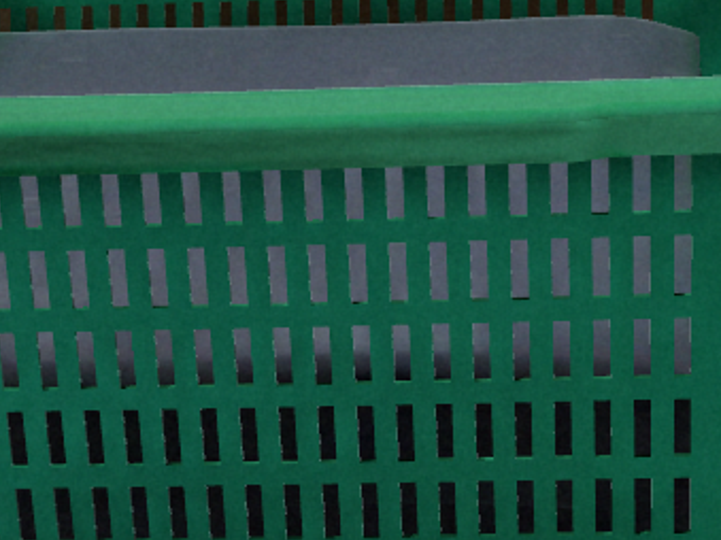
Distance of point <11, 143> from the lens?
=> 640 millimetres
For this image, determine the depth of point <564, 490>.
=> 705 millimetres
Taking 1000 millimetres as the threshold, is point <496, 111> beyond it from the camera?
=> no
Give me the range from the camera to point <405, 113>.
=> 638 millimetres
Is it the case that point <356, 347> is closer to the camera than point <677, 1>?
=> yes
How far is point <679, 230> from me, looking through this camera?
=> 665 millimetres
